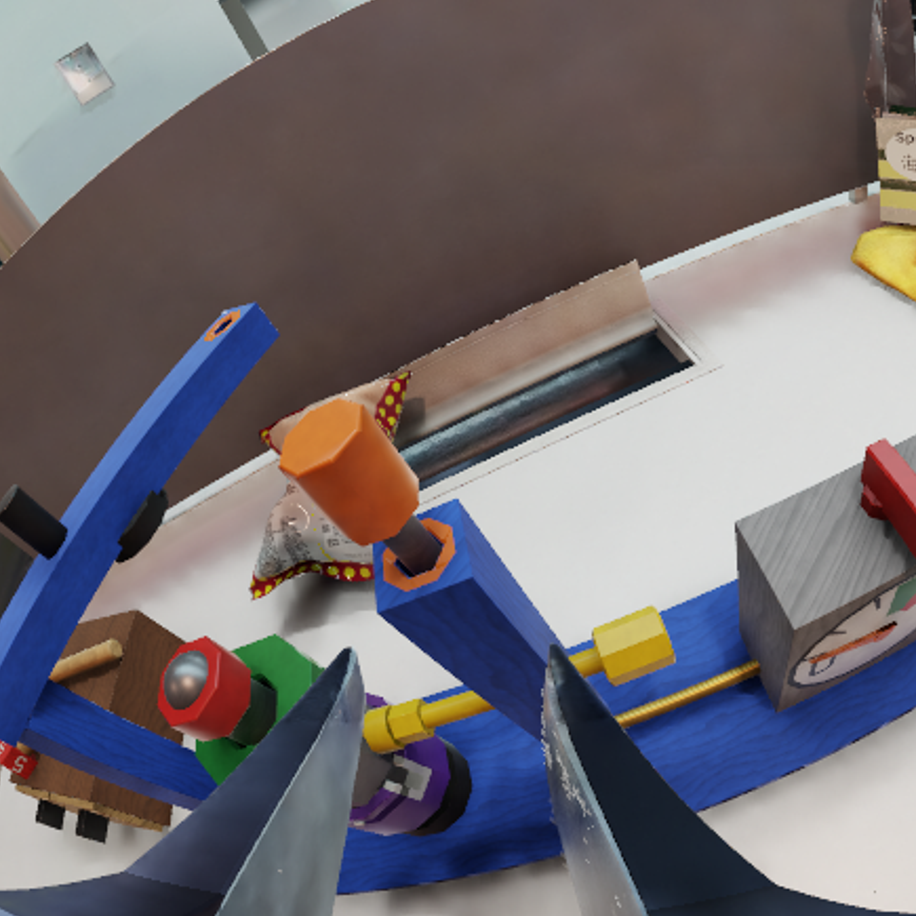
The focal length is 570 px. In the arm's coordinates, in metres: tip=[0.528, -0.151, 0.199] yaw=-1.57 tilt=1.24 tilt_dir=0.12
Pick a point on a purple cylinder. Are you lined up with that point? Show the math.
Purple cylinder: pixel (413, 805)
Where the gripper would land if lowered vertically: (631, 803)
Offset right in the image ~ -0.090 m
Offset up in the image ~ 0.001 m
Image right, in the arm's axes = (cos(yaw), sin(yaw)) = (cos(-1.57), sin(-1.57)) = (0.001, -1.000)
Image up, in the arm's axes = (-sin(yaw), cos(yaw)) = (1.000, 0.001)
Move = offset right * image right + offset up * image up = -0.090 * (0.001, -1.000) + 0.001 * (1.000, 0.001) = (0.001, 0.090) m
New position = tip + move = (0.528, -0.151) + (0.001, 0.090) = (0.529, -0.061) m
Distance to move = sqrt(0.001**2 + 0.090**2) = 0.090 m
Lined up (within 0.02 m)? 0.090 >= 0.02, so no
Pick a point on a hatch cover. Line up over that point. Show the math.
Hatch cover: pixel (523, 346)
Where the gripper would land if lowered vertically: (631, 803)
Offset right in the image ~ -0.031 m
Offset up in the image ~ 0.378 m
Image right, in the arm's axes = (cos(yaw), sin(yaw)) = (cos(-1.57), sin(-1.57)) = (0.001, -1.000)
Image up, in the arm's axes = (-sin(yaw), cos(yaw)) = (1.000, 0.001)
Move = offset right * image right + offset up * image up = -0.031 * (0.001, -1.000) + 0.378 * (1.000, 0.001) = (0.378, 0.031) m
New position = tip + move = (0.528, -0.151) + (0.378, 0.031) = (0.906, -0.120) m
Distance to move = sqrt(0.378**2 + 0.031**2) = 0.379 m
Lined up to begin with (within 0.02 m)? 0.379 >= 0.02, so no
